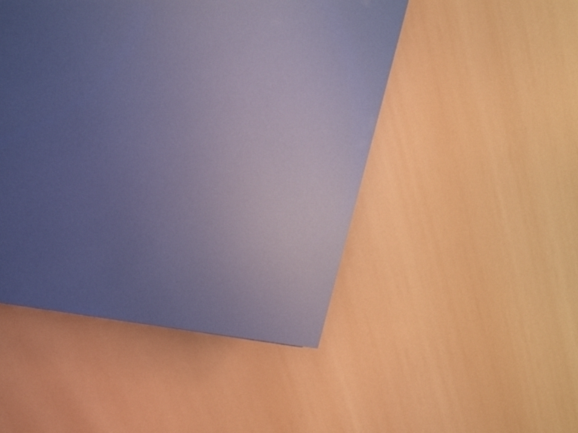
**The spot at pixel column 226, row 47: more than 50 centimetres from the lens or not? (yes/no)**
no

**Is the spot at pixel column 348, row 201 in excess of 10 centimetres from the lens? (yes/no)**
yes

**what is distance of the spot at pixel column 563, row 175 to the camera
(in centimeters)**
33.1 centimetres

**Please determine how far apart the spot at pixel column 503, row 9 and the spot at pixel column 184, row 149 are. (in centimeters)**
17.0 centimetres

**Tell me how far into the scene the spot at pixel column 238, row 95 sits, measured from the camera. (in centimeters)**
19.5 centimetres

